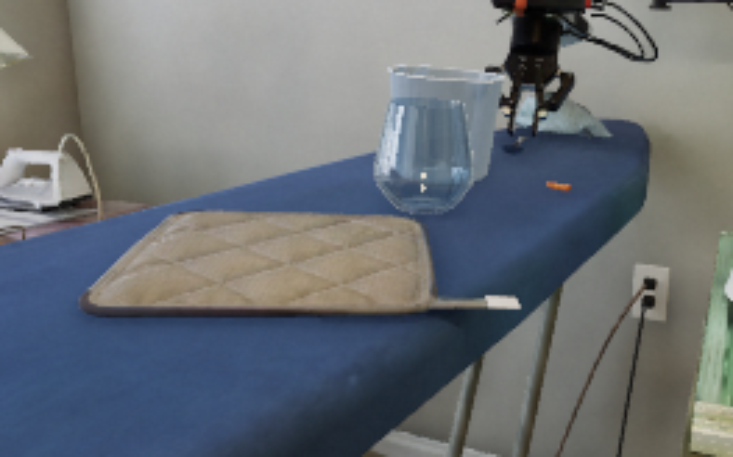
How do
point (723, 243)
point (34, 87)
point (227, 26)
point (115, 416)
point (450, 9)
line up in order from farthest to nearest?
point (34, 87) > point (227, 26) > point (450, 9) > point (723, 243) > point (115, 416)

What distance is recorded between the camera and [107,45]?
203.8cm

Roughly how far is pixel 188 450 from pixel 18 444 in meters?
0.068

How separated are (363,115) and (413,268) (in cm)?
119.7

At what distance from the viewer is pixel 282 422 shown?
1.133ft

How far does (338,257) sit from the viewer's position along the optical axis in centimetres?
52.4

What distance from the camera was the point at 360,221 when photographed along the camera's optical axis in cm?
62.3

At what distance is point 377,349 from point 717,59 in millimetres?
1120

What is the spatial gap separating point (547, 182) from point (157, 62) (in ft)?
4.653

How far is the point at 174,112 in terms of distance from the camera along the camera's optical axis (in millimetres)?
1972

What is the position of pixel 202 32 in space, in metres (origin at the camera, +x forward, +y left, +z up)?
(1.863, 0.393, 0.485)

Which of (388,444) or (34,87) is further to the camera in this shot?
(34,87)

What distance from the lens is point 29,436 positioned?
33.4cm

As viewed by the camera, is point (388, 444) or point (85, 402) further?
point (388, 444)

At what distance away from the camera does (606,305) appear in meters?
1.468

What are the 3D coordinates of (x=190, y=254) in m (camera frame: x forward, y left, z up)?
(0.535, 0.119, -0.018)

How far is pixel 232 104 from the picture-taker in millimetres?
1866

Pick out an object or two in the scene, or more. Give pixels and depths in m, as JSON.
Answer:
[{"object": "clear glass", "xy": [411, 160], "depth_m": 0.633}, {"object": "beige quilted pot holder", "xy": [296, 254], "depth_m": 0.533}, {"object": "white iron", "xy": [15, 188], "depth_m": 1.760}]
